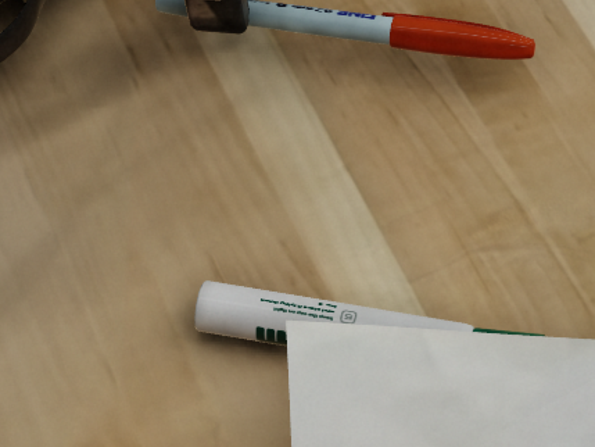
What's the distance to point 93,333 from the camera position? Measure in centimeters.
About 76.0 cm

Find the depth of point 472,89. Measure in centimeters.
About 81.8 cm

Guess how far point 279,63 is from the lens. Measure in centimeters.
About 83.0 cm

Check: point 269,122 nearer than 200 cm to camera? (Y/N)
Y

